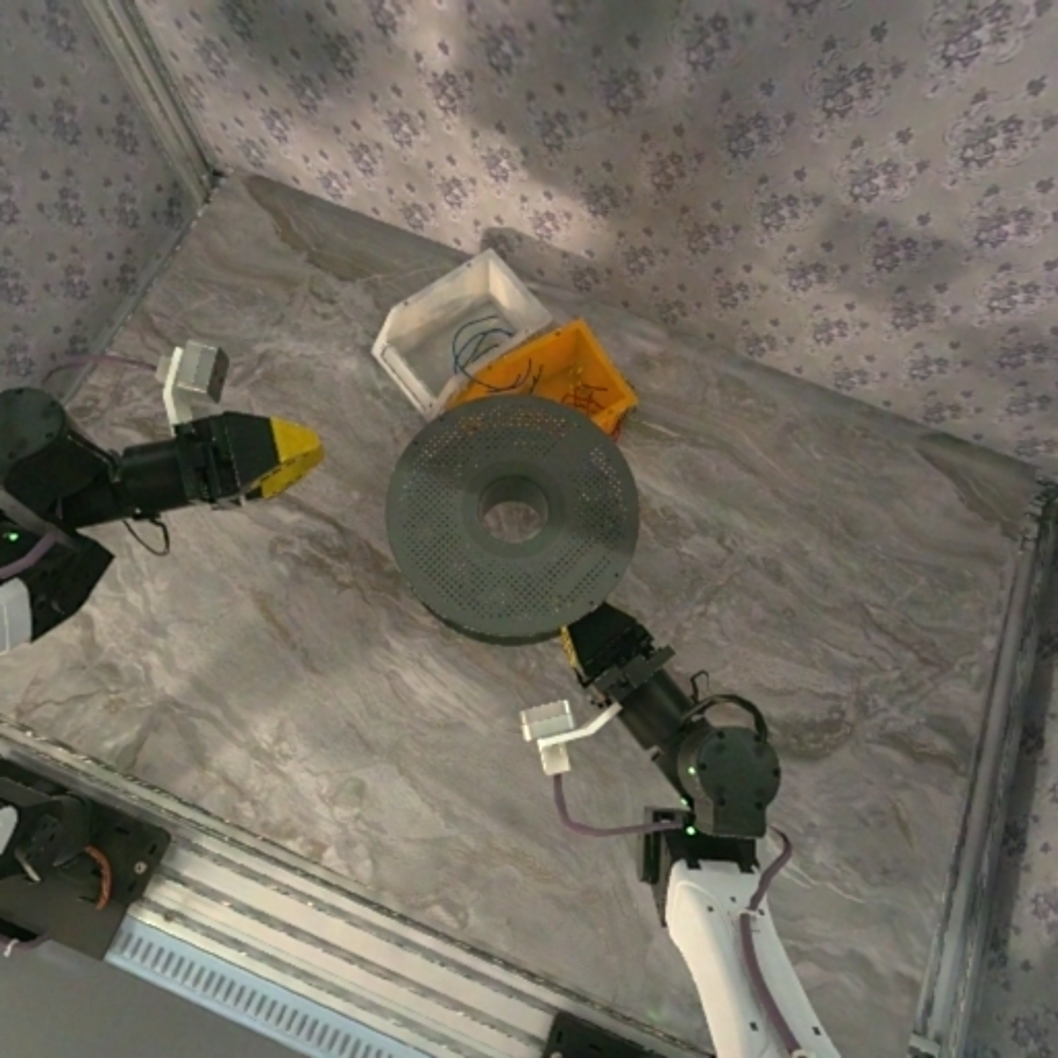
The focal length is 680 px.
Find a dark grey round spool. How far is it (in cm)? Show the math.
Position in the image: (532, 575)
Edges: (422, 605), (600, 427)
Size in pixels = sqrt((600 - 422)^2 + (605 - 427)^2) = 252 px
Physical size ≈ 20.1 cm
Depth = focal length * physical size / size in pixels = 680 * 20.1 / 252 = 54.2 cm
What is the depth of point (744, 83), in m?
0.553
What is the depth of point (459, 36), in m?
0.613
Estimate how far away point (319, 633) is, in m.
0.742
